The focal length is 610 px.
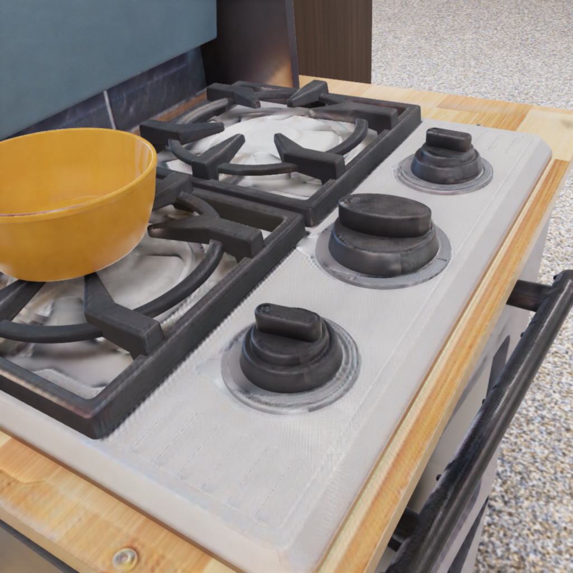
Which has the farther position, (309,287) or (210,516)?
(309,287)

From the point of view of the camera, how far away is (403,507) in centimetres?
19.0

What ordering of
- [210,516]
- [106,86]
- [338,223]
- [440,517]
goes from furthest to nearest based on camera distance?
[106,86] > [338,223] > [440,517] > [210,516]

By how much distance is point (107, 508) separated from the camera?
188mm

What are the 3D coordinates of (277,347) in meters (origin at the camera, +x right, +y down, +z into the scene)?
(-0.003, 0.020, 0.202)

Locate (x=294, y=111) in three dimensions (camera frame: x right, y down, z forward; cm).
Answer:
(0.5, -11.5, 40.2)

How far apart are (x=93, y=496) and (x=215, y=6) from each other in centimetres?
34.3

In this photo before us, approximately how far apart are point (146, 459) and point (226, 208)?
14.1cm

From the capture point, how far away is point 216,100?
0.390 m

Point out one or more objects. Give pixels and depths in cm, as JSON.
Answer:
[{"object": "stove knob", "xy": [440, 159], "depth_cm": 30.3}, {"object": "orange bowl", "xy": [66, 220], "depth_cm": 20.9}]

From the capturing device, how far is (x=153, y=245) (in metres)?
0.272

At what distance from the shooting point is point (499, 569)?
69.6cm

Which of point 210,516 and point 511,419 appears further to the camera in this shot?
point 511,419

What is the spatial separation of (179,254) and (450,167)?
0.140 metres

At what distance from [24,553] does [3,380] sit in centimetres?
5.8

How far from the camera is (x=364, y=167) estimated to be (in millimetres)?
319

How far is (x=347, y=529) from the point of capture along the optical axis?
0.582ft

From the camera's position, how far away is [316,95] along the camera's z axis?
1.251ft
